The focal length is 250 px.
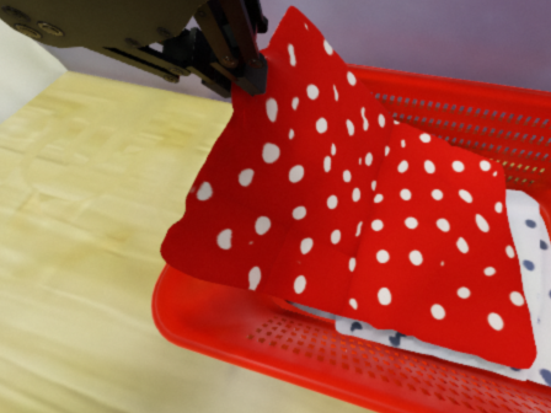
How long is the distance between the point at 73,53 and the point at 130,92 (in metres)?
0.108

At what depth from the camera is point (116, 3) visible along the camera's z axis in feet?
0.261

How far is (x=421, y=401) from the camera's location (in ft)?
0.371

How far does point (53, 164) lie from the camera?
1.269ft

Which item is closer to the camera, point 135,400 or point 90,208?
point 135,400

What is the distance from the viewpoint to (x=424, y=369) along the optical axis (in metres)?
0.168

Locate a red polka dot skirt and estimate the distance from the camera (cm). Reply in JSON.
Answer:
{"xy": [380, 203], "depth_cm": 21.1}

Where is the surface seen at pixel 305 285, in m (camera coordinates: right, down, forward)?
(0.026, 0.058, 0.184)

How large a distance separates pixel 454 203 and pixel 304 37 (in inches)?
7.43

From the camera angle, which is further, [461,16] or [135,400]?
[135,400]

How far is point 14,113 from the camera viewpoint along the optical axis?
45.3 cm

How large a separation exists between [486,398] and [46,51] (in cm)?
69.4

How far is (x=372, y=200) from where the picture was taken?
213 millimetres

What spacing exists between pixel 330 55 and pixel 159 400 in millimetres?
310

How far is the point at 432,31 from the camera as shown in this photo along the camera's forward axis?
20.4cm

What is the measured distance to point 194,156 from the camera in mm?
354

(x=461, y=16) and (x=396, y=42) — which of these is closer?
(x=461, y=16)

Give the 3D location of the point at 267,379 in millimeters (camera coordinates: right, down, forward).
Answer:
(-2, 146, 220)
